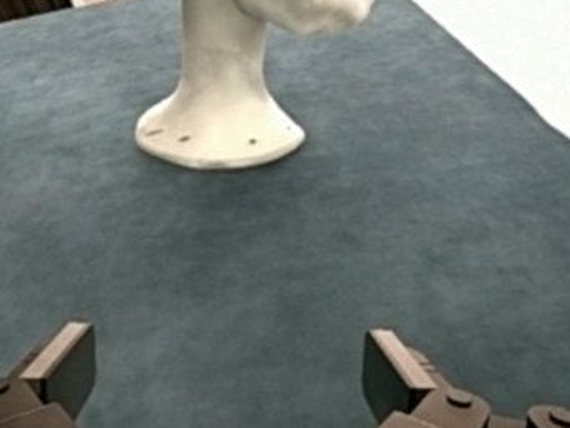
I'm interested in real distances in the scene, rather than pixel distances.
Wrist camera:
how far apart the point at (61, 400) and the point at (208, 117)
27.3 centimeters

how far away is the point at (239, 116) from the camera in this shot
35.2 centimeters

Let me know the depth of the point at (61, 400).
11.0 centimeters

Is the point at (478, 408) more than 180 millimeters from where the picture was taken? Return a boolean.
False

